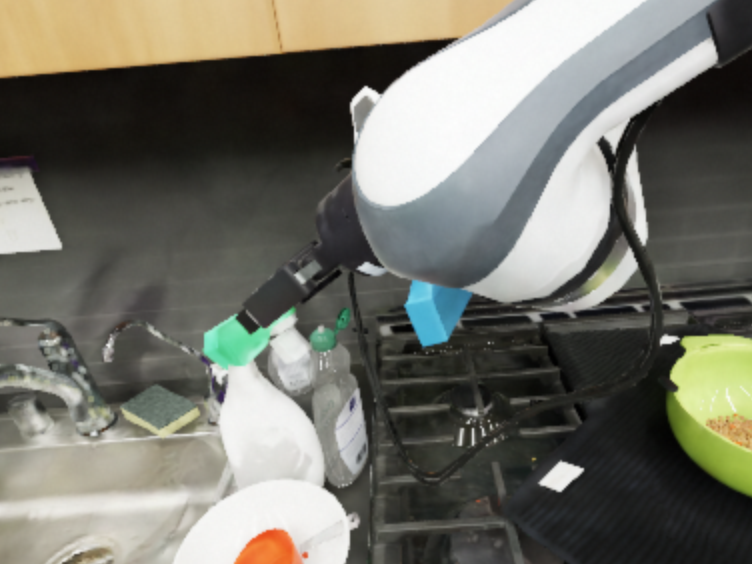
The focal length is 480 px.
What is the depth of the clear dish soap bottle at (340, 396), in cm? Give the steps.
Real size ≈ 6.2 cm
Edge pixels: (312, 401), (359, 394)
Apparent size = sqrt((359 - 312)^2 + (401 - 394)^2) = 48 px
Distance = focal length * real size / apparent size = 480 * 6.2 / 48 = 62.0 cm
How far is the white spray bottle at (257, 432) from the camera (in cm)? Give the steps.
Real size ≈ 9.9 cm
Edge pixels: (224, 444), (307, 416)
Apparent size = sqrt((307 - 224)^2 + (444 - 416)^2) = 88 px
Distance = focal length * real size / apparent size = 480 * 9.9 / 88 = 54.0 cm
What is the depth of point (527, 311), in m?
0.808
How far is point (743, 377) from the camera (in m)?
0.547
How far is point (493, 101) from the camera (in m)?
0.168
